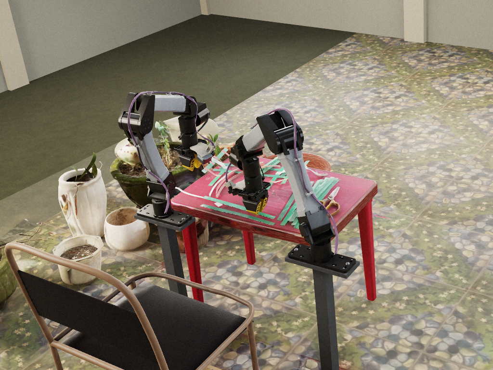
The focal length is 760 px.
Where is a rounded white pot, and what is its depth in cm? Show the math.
Pixel: (125, 233)
Edge pixels: (104, 233), (148, 224)
Size in pixels = sqrt((148 - 104)**2 + (233 - 224)**2) = 45 px
True size ~ 20.0 cm
Distance from the camera = focal length * true size / size in pixels = 760 * 20.0 / 45 = 337.8 cm
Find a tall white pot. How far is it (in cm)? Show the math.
Pixel: (89, 201)
Edge pixels: (59, 204), (106, 192)
Size in pixels = sqrt((106 - 59)**2 + (204 - 192)**2) = 49 px
True size ~ 21.5 cm
Distance from the camera = focal length * true size / size in pixels = 760 * 21.5 / 49 = 333.5 cm
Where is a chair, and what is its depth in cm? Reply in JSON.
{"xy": [184, 335], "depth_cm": 234.1}
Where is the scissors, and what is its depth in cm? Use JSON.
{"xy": [332, 202], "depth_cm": 256.0}
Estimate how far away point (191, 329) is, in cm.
236.2
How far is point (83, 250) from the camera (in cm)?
325.5
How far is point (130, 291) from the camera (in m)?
1.861
